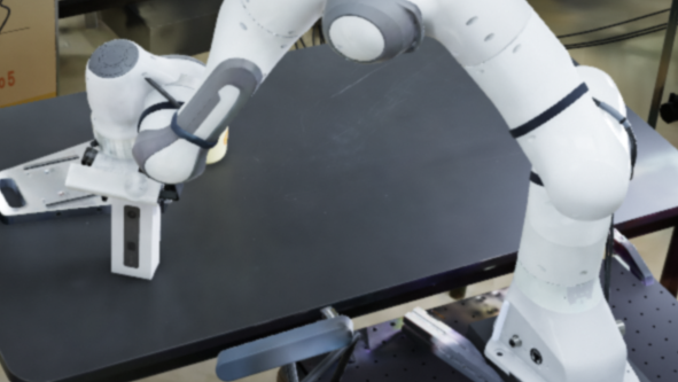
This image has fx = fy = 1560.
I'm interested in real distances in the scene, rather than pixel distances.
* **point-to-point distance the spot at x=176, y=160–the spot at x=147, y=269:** 0.40 m
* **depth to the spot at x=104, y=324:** 2.34 m
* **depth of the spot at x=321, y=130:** 2.81 m
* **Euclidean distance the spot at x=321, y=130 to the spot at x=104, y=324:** 0.65 m
